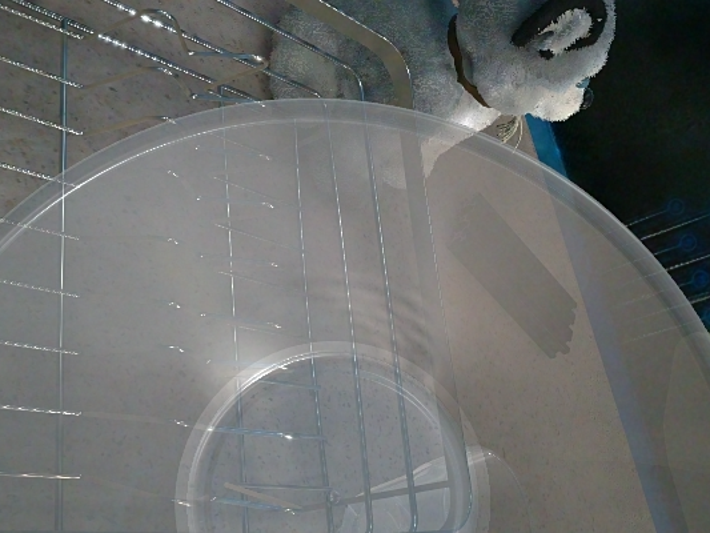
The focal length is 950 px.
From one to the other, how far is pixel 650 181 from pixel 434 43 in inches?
15.57

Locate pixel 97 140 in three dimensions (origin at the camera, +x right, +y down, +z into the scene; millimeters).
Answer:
(-147, -72, 541)

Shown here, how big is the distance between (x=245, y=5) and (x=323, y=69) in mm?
86

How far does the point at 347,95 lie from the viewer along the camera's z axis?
0.656 meters

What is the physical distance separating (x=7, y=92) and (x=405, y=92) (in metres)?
0.233

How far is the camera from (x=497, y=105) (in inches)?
23.76

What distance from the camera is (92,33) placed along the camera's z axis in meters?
0.511

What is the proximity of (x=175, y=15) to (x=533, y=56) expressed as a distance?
23.4cm

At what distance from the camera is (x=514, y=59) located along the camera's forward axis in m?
0.581

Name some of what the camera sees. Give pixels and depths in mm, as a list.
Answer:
- silver wire dish rack (36, 8): 503 mm

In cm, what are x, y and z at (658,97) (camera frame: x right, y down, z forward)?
(29.7, -16.5, 92.4)

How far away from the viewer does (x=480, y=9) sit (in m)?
0.580

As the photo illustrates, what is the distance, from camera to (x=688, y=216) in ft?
2.971

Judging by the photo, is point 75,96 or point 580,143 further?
point 580,143

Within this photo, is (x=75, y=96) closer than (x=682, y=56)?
Yes

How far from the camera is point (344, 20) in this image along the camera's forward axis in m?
0.566

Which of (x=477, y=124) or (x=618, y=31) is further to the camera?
(x=618, y=31)

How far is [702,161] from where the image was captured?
89.6cm
